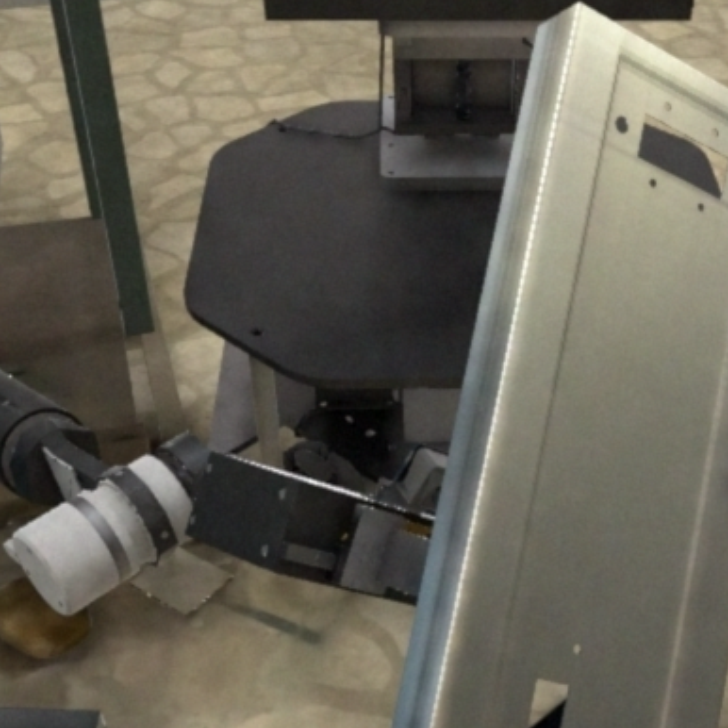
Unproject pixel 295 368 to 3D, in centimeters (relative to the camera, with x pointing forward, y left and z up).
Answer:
(113.1, 5.6, -0.5)

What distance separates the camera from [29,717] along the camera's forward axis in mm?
1001

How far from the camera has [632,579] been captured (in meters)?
0.51

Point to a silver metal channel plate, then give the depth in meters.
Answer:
[617, 562], 0.507 meters

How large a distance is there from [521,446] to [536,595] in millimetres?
56

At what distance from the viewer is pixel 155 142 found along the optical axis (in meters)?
2.17

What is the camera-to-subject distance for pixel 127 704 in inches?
49.33

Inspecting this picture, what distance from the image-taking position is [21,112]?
89.11 inches

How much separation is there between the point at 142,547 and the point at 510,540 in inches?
13.39

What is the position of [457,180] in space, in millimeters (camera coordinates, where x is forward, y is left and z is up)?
(1363, -95, 184)

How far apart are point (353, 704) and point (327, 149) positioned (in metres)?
0.58

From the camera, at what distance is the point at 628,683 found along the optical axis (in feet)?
1.65

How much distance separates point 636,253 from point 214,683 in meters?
0.86

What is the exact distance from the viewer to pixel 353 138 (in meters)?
1.46

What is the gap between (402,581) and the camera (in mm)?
600

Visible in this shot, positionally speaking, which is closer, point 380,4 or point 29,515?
point 380,4
